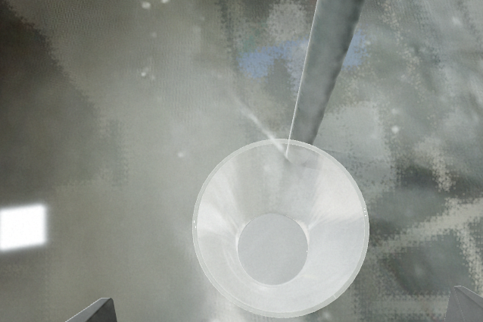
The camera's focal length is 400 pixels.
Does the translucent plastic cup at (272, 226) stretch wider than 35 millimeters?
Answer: yes
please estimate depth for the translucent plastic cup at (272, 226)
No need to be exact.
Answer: ~25 centimeters
